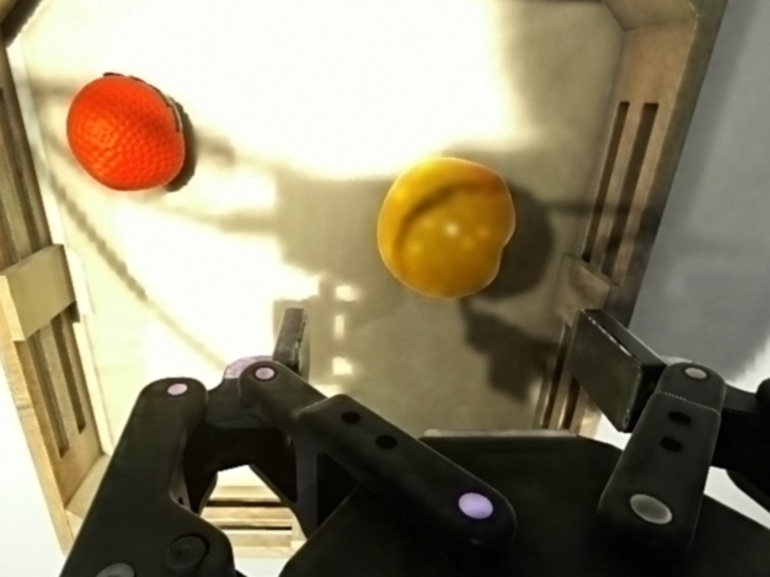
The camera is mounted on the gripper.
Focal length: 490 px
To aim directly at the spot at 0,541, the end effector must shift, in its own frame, down.
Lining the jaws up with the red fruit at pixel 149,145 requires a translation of 11 centimeters left and 5 centimeters up.
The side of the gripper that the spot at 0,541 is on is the left.
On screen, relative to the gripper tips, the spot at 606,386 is lower.
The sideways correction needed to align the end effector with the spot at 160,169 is 11 centimeters left.
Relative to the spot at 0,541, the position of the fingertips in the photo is higher.
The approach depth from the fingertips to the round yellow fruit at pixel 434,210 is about 4 centimeters.
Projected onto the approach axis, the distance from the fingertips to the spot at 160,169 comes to 6 centimeters.
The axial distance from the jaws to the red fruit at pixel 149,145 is 6 centimeters.
